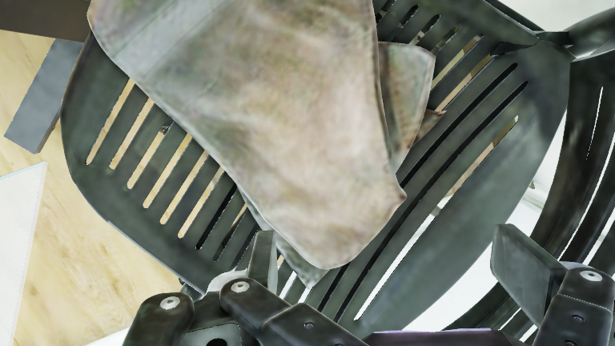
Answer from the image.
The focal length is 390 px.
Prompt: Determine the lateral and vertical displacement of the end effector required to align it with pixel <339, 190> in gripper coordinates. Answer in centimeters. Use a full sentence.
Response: To line the gripper up with pixel <339, 190> in its own frame, it should move 0.2 cm right and 5.0 cm down.

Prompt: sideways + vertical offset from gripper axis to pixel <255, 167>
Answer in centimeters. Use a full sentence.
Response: Aligning the claw with pixel <255, 167> in the tool frame takes 8.6 cm left and 4.8 cm down.

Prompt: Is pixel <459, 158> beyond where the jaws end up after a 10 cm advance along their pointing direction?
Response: Yes.

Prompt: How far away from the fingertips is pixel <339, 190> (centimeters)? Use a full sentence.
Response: The straight-line distance between the gripper tips and pixel <339, 190> is 20.4 cm.

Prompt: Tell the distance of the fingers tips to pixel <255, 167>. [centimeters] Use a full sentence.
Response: The distance separating pixel <255, 167> from the fingertips is 28.4 cm.

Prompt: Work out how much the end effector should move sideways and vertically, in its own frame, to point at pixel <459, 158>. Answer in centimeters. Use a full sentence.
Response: The in-plane displacement from the gripper axis to pixel <459, 158> amounts to 15.5 cm right and 4.7 cm down.

